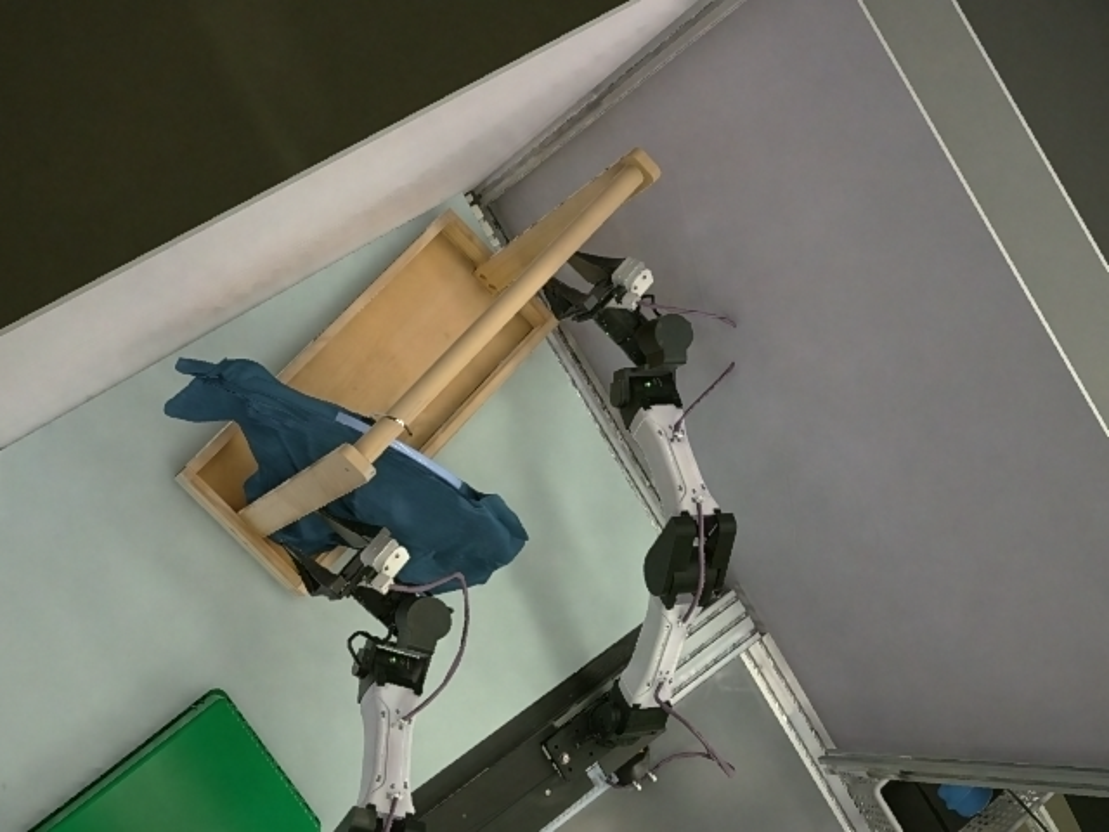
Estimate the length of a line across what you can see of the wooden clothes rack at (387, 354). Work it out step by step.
True size ~ 72.5 cm
Edges: (235, 539), (610, 164)
Size in pixels = sqrt((610 - 235)**2 + (539 - 164)**2) = 530 px
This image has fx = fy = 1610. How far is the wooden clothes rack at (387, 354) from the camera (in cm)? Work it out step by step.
Depth = focal length * true size / size in pixels = 1610 * 72.5 / 530 = 220.2 cm
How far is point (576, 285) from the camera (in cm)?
244.6
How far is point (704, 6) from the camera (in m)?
1.806
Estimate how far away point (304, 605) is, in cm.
226.4
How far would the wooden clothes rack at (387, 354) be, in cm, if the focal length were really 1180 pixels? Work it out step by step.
Depth = focal length * true size / size in pixels = 1180 * 72.5 / 530 = 161.4 cm
